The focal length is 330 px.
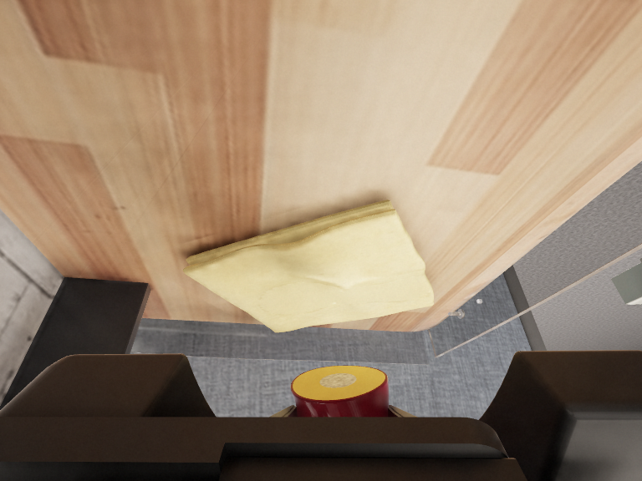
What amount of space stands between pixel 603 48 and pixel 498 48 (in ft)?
0.10

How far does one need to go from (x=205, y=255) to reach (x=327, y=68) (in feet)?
0.36

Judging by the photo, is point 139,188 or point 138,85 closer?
point 138,85

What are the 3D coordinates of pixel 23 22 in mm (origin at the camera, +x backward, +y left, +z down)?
(-84, 75, -55)

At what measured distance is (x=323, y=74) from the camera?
9.6 centimetres

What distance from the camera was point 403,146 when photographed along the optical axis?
117 millimetres

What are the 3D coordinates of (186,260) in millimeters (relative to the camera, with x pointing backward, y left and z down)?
(-172, 70, 11)

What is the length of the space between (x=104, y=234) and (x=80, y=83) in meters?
0.08

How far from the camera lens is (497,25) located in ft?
0.28

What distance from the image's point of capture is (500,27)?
86 millimetres

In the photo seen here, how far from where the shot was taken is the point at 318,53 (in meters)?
0.09

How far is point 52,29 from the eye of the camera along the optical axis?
0.09 m

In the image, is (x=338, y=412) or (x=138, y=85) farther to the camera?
(x=338, y=412)

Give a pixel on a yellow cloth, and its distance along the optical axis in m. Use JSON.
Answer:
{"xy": [348, 271], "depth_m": 0.168}

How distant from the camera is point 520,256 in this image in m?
0.18

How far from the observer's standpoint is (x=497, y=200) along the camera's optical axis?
142mm

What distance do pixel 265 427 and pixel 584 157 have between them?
0.475 ft

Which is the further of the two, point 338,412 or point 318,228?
point 318,228
